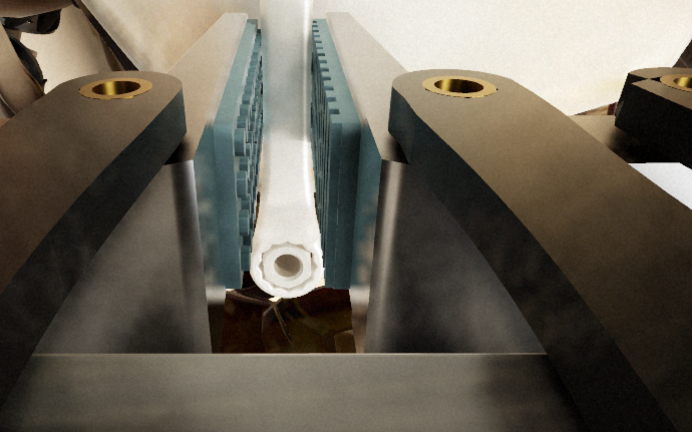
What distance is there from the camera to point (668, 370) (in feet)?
0.064

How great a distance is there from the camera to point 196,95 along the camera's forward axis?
6.0 centimetres

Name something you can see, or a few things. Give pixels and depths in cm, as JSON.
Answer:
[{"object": "grey box spanner", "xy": [279, 264], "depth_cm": 13.8}]

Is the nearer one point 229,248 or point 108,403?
point 108,403

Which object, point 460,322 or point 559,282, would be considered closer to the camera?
point 559,282

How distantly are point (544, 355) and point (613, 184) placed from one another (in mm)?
11

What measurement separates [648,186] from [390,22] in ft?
0.309

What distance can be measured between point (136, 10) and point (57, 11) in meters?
0.742

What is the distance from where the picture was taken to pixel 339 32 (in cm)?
9.1

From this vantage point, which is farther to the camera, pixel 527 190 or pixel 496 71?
pixel 496 71

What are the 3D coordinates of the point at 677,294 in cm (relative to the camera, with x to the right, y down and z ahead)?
(1.3, 0.3, 2.3)

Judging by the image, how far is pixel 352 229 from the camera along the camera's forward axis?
6.3 centimetres

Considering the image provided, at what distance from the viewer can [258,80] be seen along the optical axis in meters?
0.093

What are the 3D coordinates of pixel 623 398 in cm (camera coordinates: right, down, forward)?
(0.9, 0.6, 2.0)

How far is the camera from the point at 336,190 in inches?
2.41

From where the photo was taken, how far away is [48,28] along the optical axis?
715 mm

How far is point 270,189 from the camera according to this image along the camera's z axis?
111mm
